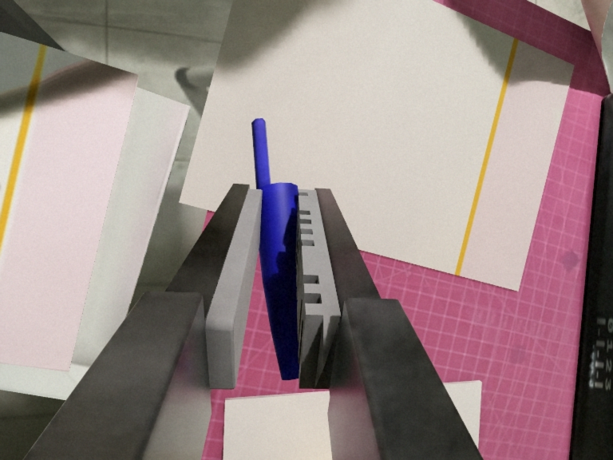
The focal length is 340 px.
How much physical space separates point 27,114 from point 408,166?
191 millimetres

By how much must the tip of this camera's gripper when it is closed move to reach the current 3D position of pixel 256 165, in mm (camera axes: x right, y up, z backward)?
(-6, 11, -2)

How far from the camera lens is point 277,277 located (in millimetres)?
71

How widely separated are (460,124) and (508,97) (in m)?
0.038

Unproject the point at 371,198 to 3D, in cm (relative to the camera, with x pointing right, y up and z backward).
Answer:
(3.7, 1.8, -19.3)

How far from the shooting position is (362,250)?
193 millimetres

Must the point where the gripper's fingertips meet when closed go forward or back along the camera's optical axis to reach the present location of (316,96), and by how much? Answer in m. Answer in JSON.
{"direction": "forward", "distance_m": 0.105}

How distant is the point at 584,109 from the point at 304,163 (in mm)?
192

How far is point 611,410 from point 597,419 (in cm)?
1.3

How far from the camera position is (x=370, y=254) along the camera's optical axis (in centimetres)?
19.5

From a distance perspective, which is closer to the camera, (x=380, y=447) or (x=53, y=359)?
(x=380, y=447)

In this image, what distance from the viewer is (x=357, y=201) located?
0.191 meters

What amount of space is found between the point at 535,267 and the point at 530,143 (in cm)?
7.9

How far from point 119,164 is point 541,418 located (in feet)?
0.973

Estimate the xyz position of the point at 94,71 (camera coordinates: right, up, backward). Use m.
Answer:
(-0.100, 0.075, -0.161)

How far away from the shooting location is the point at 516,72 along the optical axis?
0.210 meters

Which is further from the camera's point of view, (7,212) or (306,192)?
(7,212)

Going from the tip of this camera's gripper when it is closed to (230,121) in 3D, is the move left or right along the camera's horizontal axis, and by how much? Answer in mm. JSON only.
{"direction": "left", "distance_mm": 33}

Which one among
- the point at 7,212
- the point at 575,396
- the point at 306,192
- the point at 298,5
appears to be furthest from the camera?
the point at 575,396

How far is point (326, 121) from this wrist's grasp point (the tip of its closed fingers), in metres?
0.121

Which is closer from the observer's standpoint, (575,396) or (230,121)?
(230,121)

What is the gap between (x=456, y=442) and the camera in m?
0.023

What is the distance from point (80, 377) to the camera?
0.166 m

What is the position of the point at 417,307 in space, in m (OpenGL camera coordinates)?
(0.065, -0.046, -0.203)

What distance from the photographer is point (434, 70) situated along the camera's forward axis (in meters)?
0.198

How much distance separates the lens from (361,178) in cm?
19.1

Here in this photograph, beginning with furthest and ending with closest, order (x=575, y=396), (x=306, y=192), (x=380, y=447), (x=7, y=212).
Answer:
(x=575, y=396) > (x=7, y=212) > (x=306, y=192) > (x=380, y=447)
